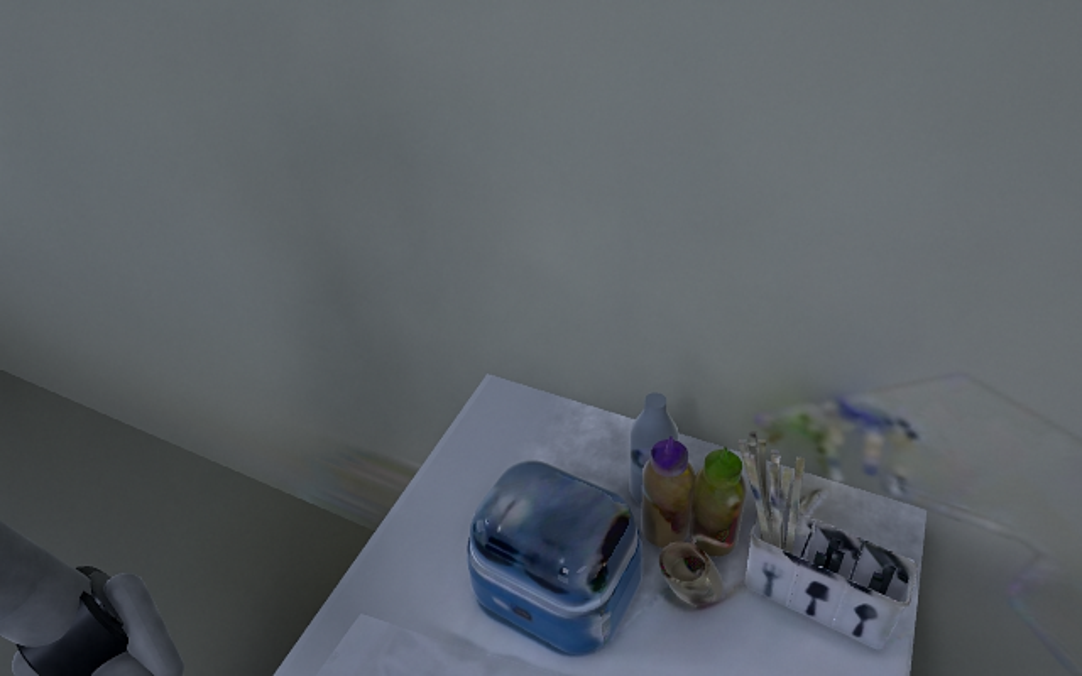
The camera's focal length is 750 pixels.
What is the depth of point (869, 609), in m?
0.851
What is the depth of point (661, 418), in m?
0.968
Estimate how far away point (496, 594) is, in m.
0.924
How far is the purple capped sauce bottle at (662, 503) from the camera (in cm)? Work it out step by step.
Actual size: about 6.2 cm
Opposite edges: (642, 501), (691, 506)
Apparent size = sqrt((691 - 642)^2 + (506 - 501)^2) = 49 px
Depth = focal length * actual size / apparent size = 750 * 6.2 / 49 = 94.9 cm
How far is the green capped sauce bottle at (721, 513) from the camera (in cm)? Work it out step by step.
Actual size: about 6.3 cm
Opposite edges: (691, 510), (741, 516)
Apparent size = sqrt((741 - 691)^2 + (516 - 510)^2) = 50 px
Depth = focal length * actual size / apparent size = 750 * 6.3 / 50 = 94.5 cm
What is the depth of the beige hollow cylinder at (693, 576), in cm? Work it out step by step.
Actual size: about 9.1 cm
Opposite edges: (664, 547), (716, 599)
Apparent size = sqrt((716 - 664)^2 + (599 - 547)^2) = 74 px
Depth = focal length * actual size / apparent size = 750 * 9.1 / 74 = 92.2 cm
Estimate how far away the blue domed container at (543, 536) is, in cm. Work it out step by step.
Actual size: about 19.1 cm
Opposite edges: (483, 498), (625, 569)
Apparent size = sqrt((625 - 483)^2 + (569 - 498)^2) = 159 px
Depth = focal length * actual size / apparent size = 750 * 19.1 / 159 = 90.1 cm
